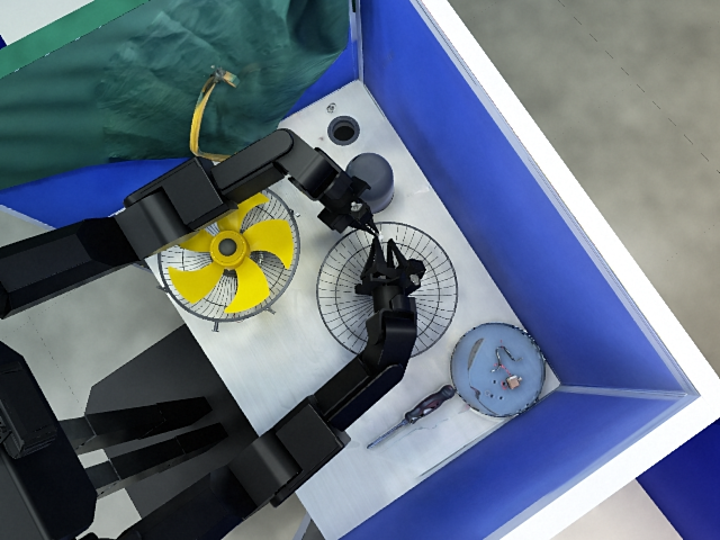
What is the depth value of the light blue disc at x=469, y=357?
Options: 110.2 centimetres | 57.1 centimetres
110.2 centimetres
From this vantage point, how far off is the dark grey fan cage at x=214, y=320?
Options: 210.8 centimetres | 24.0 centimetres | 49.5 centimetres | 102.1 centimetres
102.1 centimetres
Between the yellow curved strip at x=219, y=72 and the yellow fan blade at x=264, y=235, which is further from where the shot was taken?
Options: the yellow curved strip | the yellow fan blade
the yellow fan blade
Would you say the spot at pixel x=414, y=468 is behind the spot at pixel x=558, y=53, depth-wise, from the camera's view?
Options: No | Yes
No
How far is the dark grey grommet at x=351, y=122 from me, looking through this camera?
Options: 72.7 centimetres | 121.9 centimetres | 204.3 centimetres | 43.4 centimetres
121.9 centimetres
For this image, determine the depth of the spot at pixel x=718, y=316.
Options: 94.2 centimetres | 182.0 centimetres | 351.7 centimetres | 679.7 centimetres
182.0 centimetres
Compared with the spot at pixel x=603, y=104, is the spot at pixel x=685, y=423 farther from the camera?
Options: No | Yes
No
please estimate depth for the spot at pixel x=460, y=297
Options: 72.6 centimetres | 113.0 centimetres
113.0 centimetres
